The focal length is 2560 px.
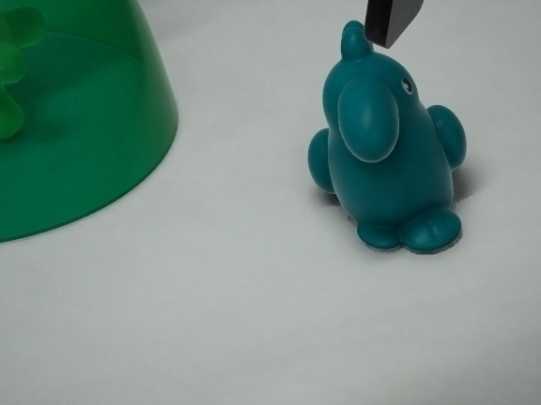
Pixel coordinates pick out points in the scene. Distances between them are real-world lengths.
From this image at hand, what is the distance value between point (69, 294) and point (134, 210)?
52mm

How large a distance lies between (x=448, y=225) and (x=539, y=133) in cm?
7.4

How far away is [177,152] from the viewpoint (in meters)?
0.915

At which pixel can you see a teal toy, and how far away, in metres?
(363, 140), 0.819 metres

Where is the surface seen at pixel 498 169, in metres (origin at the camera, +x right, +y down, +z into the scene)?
(0.080, -0.012, 0.895)

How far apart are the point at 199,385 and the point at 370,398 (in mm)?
54

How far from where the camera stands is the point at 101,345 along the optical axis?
2.693 ft

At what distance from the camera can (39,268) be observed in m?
0.859

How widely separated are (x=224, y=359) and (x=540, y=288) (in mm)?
107

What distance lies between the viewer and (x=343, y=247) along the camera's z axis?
860 mm

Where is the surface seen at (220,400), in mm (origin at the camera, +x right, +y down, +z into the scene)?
(-16, 62, 794)

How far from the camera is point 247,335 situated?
821mm

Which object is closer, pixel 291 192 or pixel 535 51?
pixel 291 192

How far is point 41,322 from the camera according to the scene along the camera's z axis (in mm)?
833

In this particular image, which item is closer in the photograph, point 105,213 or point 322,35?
point 105,213

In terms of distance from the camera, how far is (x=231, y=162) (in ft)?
2.977

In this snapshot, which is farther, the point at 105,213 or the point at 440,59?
the point at 440,59

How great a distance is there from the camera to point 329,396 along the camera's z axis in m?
0.793
